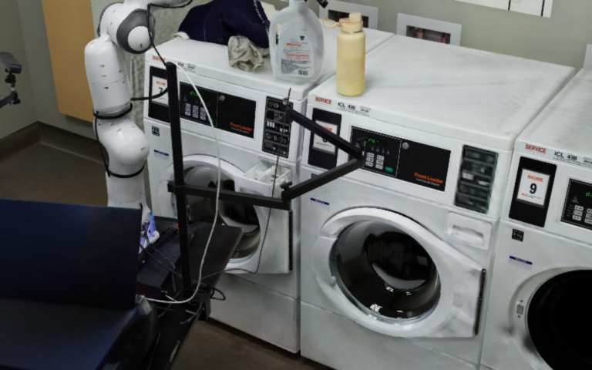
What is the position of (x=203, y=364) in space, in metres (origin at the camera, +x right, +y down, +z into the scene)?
(-0.360, 0.698, 3.265)

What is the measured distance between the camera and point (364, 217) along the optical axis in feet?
8.94

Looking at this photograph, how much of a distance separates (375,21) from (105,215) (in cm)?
166.7

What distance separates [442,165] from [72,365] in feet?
4.04

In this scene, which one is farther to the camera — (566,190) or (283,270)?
(283,270)

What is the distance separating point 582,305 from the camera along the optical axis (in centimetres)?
305.0

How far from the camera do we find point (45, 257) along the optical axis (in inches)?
86.13

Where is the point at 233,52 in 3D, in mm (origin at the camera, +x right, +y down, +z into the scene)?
(-218, -465, 2961)

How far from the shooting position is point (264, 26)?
9.732ft

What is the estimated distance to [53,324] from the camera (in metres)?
2.12

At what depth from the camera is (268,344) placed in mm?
3371

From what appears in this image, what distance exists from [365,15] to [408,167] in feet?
3.35

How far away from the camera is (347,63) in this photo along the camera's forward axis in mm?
2659

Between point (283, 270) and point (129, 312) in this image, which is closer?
point (129, 312)

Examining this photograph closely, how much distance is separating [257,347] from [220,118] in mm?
974

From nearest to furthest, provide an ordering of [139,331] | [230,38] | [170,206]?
[139,331]
[230,38]
[170,206]

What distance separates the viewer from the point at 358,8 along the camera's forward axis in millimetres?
3422
